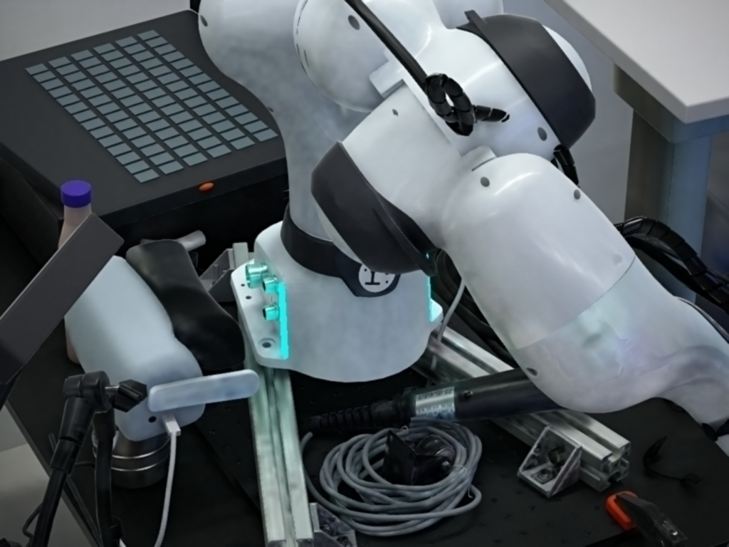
The spot at pixel (686, 100) vs the coiled gray cable located at (372, 446), which is nearer the lens? -> The coiled gray cable located at (372, 446)
What's the depth of the black cylinder located at (496, 397) in this frame in feet? No need to be exact. -> Around 6 ft
Estimate the distance between the camera and the spot at pixel (243, 2). (Unit: feet) No need to be exact. -> Around 6 ft
Could you estimate how far the spot at pixel (142, 82) is from the camera in feet? No need to be exact. -> Around 8 ft
What's the range from the camera to the spot at pixel (619, 107) in feet? No need to be exact. -> Around 11 ft
Roughly how far is the black cylinder located at (496, 397) from the spot at pixel (162, 448) in the actual scene in feet? No need to be exact. -> Around 1 ft
